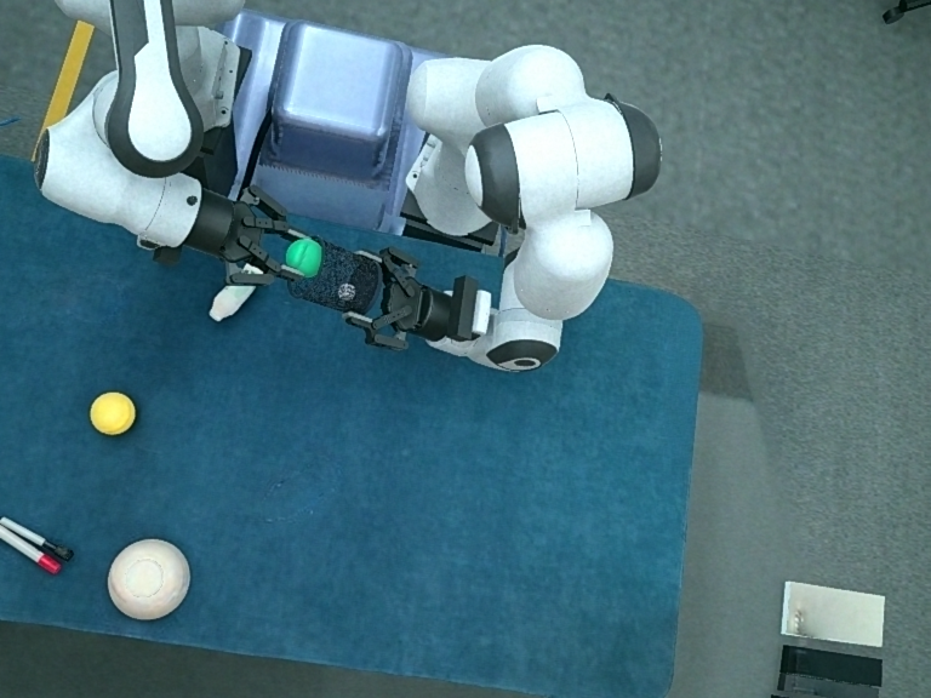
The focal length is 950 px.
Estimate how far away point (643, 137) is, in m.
1.025
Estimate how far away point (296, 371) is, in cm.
155.1
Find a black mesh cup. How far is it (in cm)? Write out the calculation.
Location: (369, 284)
Endpoints: (325, 306), (350, 251)
Size in pixels = sqrt((350 - 325)**2 + (306 - 251)**2) = 60 px
Physical size ~ 8.2 cm
Depth = focal length * physical size / size in pixels = 950 * 8.2 / 60 = 129.8 cm
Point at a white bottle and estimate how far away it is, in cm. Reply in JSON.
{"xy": [223, 299], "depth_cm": 152.1}
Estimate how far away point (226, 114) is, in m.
1.620
